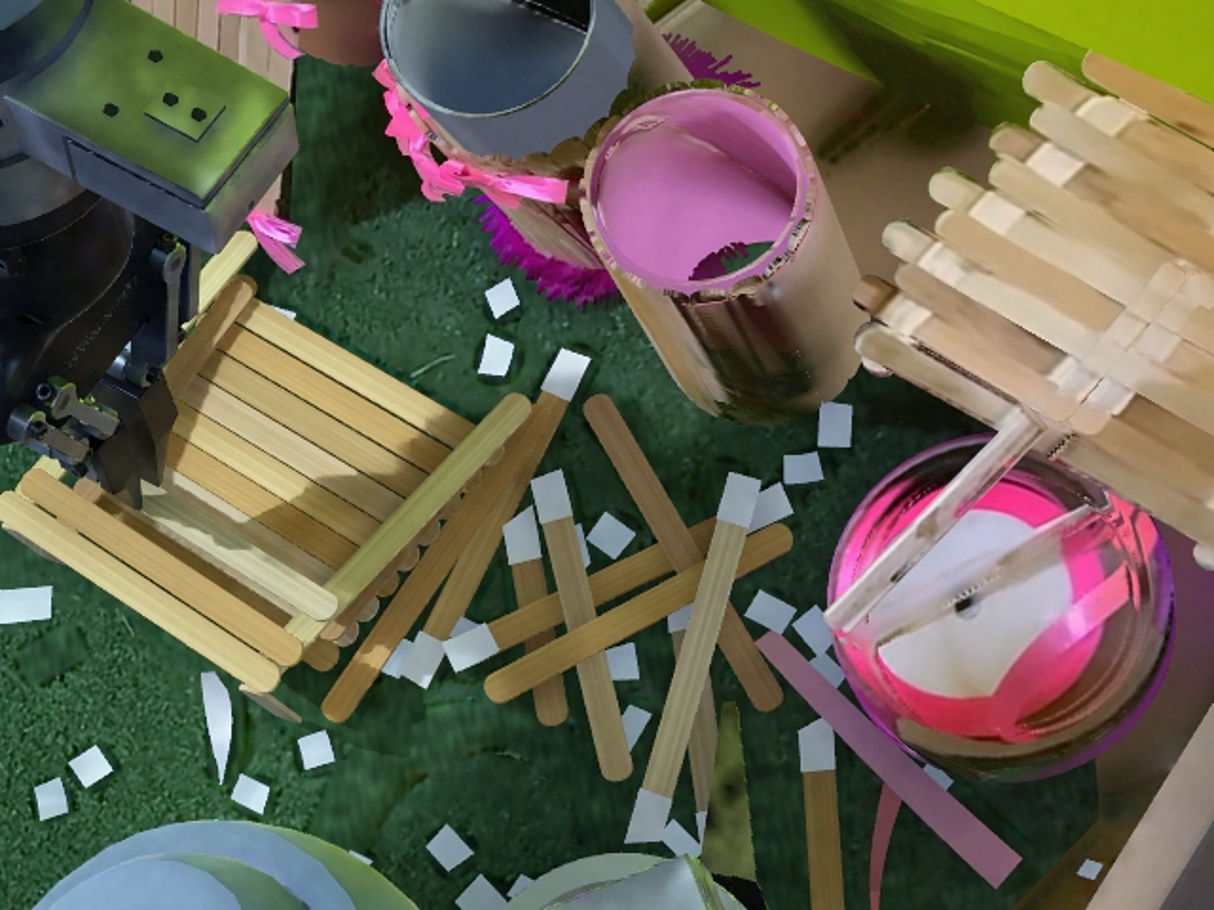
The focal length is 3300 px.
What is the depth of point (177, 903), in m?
0.601
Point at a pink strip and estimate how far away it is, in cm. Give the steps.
Pixel: (943, 823)
Edge pixels: (757, 641), (1008, 873)
Size in the image = √((1008 − 757)² + (873 − 641)²) = 342 px
Real size ≈ 10.3 cm
Distance = focal length × real size ÷ size in the image = 3300 × 10.3 ÷ 342 = 99.4 cm
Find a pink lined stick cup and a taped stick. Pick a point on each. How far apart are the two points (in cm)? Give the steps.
Pink lined stick cup: at (708, 141), depth ≈ 96.0 cm
Taped stick: at (666, 755), depth ≈ 99.1 cm
Gap across the image ≈ 18.2 cm
Depth gap = 99.1 − 96.0 = 3.1 cm
Distance = √(gap across the image² + depth gap²) = √(18.2² + 3.1²) = 18.5 cm
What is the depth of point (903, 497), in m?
0.986
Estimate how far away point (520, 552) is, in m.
1.021
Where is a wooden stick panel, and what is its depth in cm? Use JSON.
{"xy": [1048, 245], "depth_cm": 92.3}
